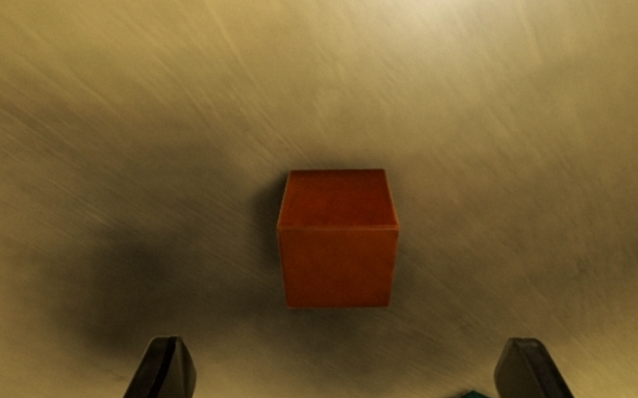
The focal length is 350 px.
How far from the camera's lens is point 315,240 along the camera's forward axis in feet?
0.37

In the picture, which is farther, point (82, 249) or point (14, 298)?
point (14, 298)

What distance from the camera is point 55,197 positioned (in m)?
0.16

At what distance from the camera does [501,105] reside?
0.13 meters

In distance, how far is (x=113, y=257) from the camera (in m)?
0.17

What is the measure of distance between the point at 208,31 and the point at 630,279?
225 mm

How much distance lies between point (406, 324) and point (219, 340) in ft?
0.36

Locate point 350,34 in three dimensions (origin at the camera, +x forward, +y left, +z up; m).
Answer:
(0.116, -0.011, 0.054)

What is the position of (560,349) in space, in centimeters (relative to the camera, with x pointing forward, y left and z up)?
(20.6, -14.7, -9.1)

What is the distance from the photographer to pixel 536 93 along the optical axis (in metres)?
0.12

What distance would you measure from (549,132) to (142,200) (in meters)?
0.17

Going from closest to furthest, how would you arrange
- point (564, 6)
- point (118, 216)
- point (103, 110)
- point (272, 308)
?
point (564, 6)
point (103, 110)
point (118, 216)
point (272, 308)

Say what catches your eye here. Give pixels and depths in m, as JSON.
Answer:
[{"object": "red block", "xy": [349, 238], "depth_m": 0.113}]

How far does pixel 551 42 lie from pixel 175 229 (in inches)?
6.52

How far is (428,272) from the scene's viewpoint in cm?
17.4

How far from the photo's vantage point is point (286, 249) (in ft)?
0.38

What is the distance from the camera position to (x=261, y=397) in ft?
0.80

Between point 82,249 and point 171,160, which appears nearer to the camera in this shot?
point 171,160
